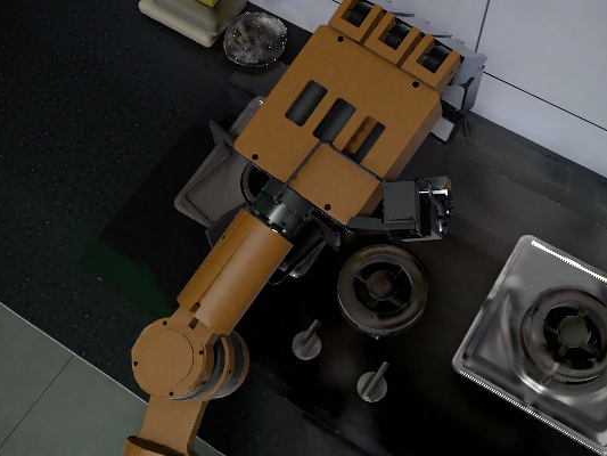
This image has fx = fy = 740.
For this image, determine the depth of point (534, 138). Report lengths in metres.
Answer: 0.994 metres
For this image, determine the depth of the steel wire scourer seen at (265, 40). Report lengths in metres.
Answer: 1.046 metres
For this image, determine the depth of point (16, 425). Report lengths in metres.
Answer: 1.695 metres
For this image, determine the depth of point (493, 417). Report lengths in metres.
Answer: 0.841 metres
